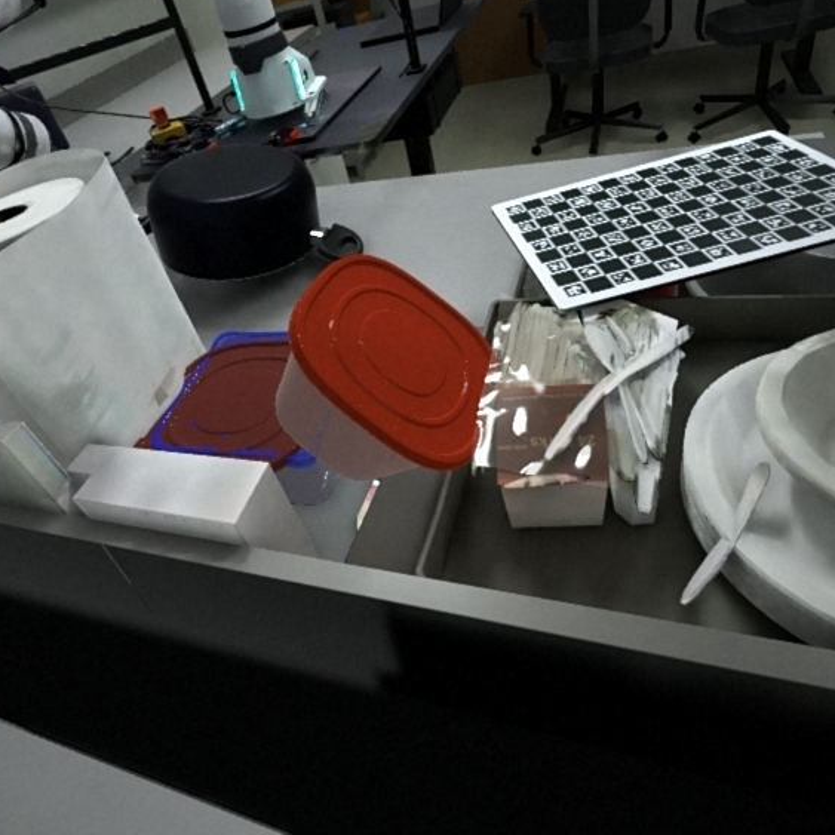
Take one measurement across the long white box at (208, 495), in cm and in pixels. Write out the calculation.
Real size ≈ 17.9 cm
Endpoints: (65, 470), (293, 510)
Size in the image = sqrt((293 - 65)^2 + (510 - 470)^2) = 231 px
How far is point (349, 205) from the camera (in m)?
1.003
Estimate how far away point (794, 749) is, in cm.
29.5
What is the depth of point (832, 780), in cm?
30.3
